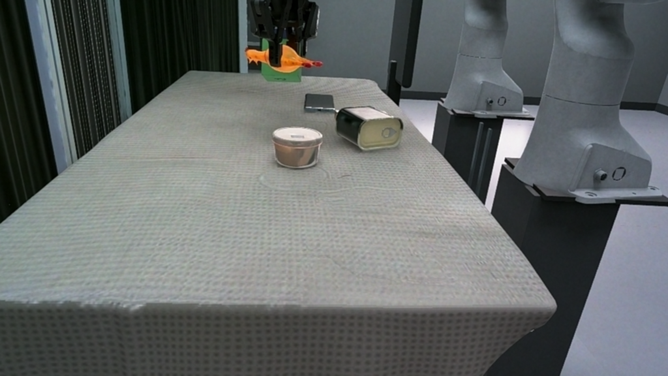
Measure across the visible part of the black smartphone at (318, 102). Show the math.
Physical size ≈ 7.3 cm
Opposite edges: (304, 101), (333, 103)
Size in pixels = √((333 - 304)² + (103 - 101)²) = 29 px
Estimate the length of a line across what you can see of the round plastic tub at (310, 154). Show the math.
Physical size ≈ 7.0 cm
Opposite edges: (275, 158), (318, 155)
Size in pixels = √((318 - 275)² + (158 - 155)²) = 43 px
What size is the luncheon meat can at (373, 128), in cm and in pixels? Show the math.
Physical size ≈ 13.2 cm
Opposite edges: (334, 128), (402, 128)
Size in pixels = 402 - 334 = 68 px
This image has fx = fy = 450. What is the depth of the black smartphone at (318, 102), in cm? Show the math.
Depth = focal length × physical size / size in pixels = 450 × 7.3 / 29 = 113.3 cm
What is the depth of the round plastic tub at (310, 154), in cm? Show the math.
Depth = focal length × physical size / size in pixels = 450 × 7.0 / 43 = 73.3 cm
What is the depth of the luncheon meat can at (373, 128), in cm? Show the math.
Depth = focal length × physical size / size in pixels = 450 × 13.2 / 68 = 87.4 cm
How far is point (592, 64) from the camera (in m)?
0.642
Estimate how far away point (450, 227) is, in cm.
58.0
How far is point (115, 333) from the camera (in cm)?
41.4
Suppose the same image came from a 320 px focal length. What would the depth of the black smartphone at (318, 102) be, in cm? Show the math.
Depth = focal length × physical size / size in pixels = 320 × 7.3 / 29 = 80.6 cm
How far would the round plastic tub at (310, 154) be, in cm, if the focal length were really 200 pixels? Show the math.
Depth = focal length × physical size / size in pixels = 200 × 7.0 / 43 = 32.6 cm
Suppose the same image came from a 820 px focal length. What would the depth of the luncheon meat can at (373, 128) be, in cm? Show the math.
Depth = focal length × physical size / size in pixels = 820 × 13.2 / 68 = 159.2 cm
